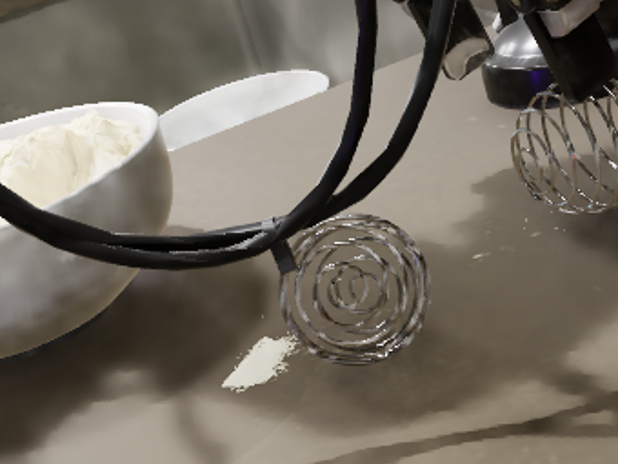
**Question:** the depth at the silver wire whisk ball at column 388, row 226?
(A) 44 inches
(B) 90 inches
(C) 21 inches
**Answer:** C

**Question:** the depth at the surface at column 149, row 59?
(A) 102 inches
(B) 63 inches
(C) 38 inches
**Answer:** B

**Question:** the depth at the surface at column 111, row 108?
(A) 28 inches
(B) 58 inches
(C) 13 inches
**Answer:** A

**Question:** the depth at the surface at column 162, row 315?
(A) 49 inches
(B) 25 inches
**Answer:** B

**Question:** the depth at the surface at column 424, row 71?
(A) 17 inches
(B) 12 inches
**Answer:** A

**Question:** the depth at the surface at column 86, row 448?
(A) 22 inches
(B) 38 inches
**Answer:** A

